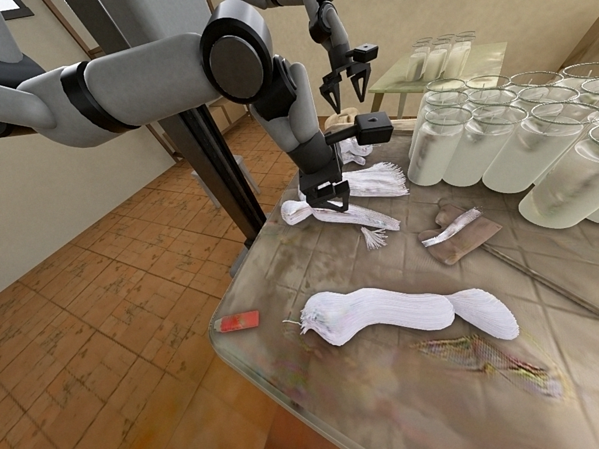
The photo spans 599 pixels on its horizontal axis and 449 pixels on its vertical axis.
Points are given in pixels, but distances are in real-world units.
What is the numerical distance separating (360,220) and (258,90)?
30.5 cm

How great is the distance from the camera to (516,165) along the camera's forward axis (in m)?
0.345

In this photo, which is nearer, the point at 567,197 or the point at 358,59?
the point at 567,197

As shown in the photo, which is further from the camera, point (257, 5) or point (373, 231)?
point (257, 5)

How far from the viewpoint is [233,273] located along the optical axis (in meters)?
0.973

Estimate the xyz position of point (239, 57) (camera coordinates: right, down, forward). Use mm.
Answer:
(-52, -144, 156)

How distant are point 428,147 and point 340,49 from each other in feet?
1.108

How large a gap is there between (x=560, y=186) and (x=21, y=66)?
0.727m

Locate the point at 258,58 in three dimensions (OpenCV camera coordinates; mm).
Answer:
(-36, -145, 159)

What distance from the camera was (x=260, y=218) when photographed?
88.0 centimetres

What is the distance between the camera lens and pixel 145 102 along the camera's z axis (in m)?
0.185

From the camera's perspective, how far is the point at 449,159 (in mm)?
396

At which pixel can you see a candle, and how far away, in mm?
(482,95), 396 mm

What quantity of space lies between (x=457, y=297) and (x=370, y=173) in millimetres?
319

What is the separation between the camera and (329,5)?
1.360 ft

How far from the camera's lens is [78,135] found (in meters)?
0.204

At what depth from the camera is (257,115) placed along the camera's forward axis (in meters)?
0.241

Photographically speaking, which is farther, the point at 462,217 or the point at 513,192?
the point at 513,192
